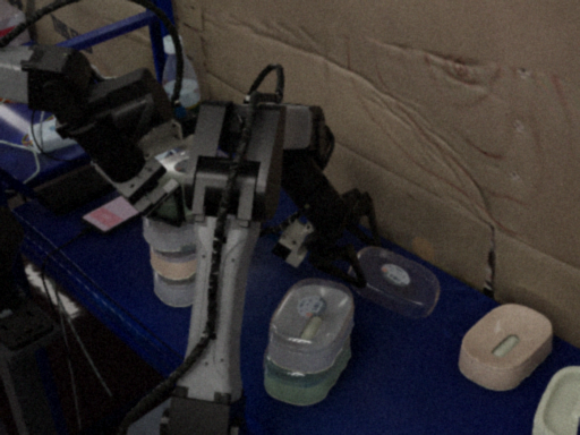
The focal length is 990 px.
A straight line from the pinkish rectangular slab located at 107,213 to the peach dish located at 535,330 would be 0.7 m long.
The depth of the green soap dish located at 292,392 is 1.3 m.
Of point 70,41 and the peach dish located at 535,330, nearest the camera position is the peach dish located at 535,330.
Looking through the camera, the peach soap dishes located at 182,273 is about 1.4 m away.
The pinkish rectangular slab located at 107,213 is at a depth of 1.6 m.
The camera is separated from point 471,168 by 1.3 m.
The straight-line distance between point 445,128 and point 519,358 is 0.3 m.
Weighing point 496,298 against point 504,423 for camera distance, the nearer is point 504,423.
